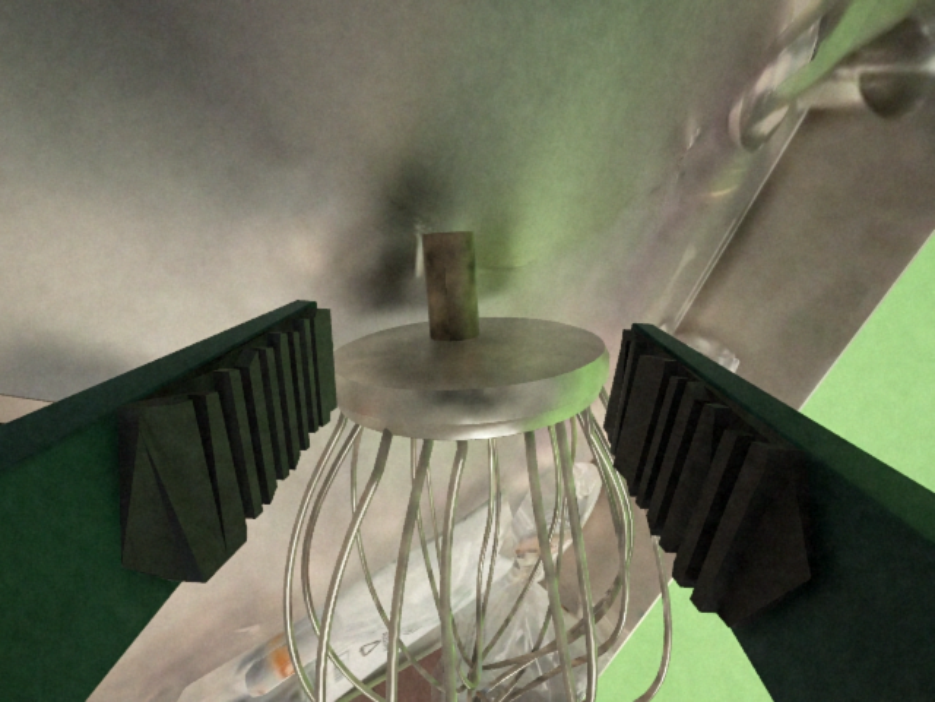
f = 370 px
Input: How far left/right, up/down and in/out from the fingertips is the point at x=458, y=566? No need to be exact.
Output: left: 0.02 meters, then down: 0.29 meters, then forward: 0.19 meters
Input: How far sideways, vertically and forward or back is the wire whisk at pixel x=514, y=388 from the tool tip? No need to be exact.
Output: right: 0.01 meters, then down: 0.02 meters, then forward: 0.03 meters
Input: What's the depth to the point at x=517, y=357? No need to be exact.
Output: 0.14 meters
Input: How far away along the pointing direction is the point at x=598, y=367 from the gripper fingertips? No need to be exact.
Output: 0.05 meters
